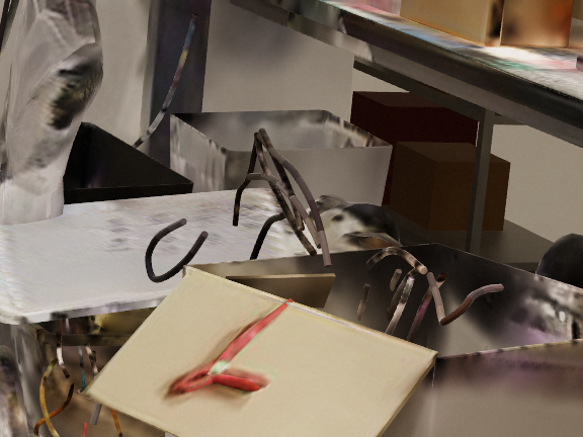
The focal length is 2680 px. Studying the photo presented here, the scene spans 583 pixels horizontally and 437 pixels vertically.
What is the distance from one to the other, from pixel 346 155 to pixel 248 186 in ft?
0.54

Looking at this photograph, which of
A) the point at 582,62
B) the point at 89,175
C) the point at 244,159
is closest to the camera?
the point at 582,62

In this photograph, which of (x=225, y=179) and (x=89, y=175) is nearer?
(x=225, y=179)

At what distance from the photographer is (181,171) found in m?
3.81

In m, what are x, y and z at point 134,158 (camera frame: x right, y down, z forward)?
(-0.223, -0.085, 3.794)

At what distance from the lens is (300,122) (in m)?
3.98

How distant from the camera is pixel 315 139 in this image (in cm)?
400.3

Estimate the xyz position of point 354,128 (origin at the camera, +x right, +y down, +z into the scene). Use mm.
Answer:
(92, -130, 3890)

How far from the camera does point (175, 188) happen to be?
11.722 ft

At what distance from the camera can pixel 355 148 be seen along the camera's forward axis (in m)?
3.72

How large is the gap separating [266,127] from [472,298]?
1.59 m

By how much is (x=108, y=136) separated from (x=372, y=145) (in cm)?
38.8

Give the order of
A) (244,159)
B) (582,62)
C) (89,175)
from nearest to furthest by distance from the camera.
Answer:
(582,62) < (244,159) < (89,175)

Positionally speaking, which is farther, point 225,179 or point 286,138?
point 286,138

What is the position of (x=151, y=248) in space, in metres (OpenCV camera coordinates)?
(-0.139, 0.030, 2.666)

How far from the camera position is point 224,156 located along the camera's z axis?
3.62 metres

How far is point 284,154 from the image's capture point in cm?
365.1

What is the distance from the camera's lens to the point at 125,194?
3527mm

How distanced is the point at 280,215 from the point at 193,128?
1189 millimetres

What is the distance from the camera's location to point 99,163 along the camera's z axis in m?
3.92

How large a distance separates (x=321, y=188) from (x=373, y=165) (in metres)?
0.09

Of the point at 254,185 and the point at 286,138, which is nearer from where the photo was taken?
the point at 254,185

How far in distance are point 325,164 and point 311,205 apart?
119.9 centimetres
